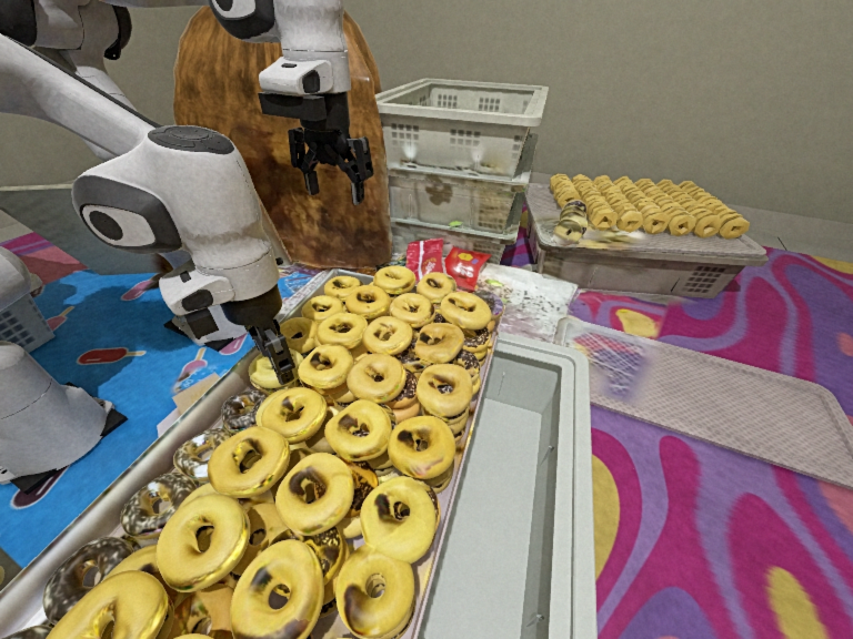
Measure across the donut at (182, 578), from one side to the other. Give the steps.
Real span ≈ 7.9 cm
Edges: (173, 514), (230, 571)
Span in pixels = √((230 - 173)² + (571 - 514)²) = 81 px
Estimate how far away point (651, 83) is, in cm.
138.7
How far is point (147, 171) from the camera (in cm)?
33.4
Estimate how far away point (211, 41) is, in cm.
89.0
